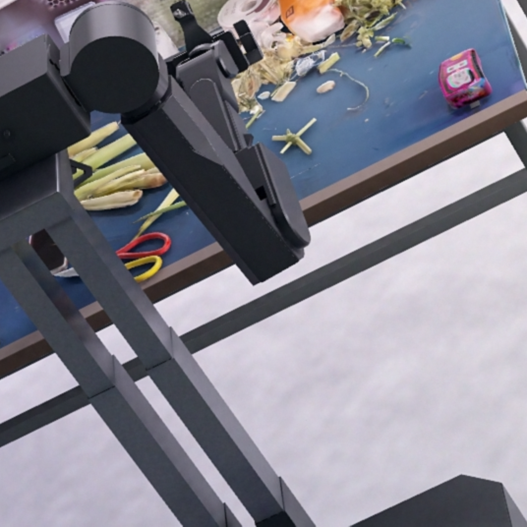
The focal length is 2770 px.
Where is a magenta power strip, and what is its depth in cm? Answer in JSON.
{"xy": [468, 83], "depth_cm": 416.2}
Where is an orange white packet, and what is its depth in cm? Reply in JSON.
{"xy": [303, 11], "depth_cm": 451.7}
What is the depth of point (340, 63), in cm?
444.9
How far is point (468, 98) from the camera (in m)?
4.164
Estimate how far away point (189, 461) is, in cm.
405.5
